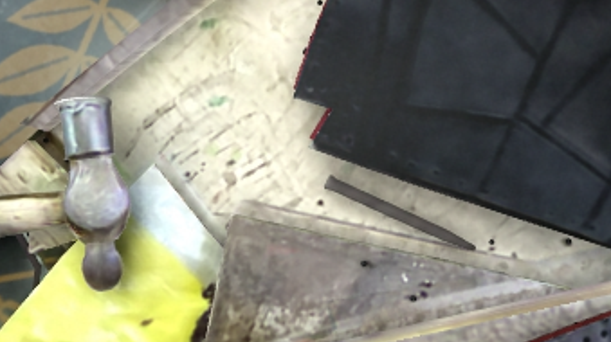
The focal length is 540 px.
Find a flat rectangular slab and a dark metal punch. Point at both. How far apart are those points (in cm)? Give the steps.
Flat rectangular slab: pixel (298, 270), depth ≈ 28.2 cm
Dark metal punch: pixel (458, 242), depth ≈ 29.5 cm
Gap in the image plane ≈ 9.0 cm
Depth gap = 29.5 − 28.2 = 1.3 cm
Total distance = √(gap in the image plane² + depth gap²) = √(9.0² + 1.3²) = 9.1 cm
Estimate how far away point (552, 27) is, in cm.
24.0
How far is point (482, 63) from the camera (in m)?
0.25
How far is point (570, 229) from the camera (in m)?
0.27
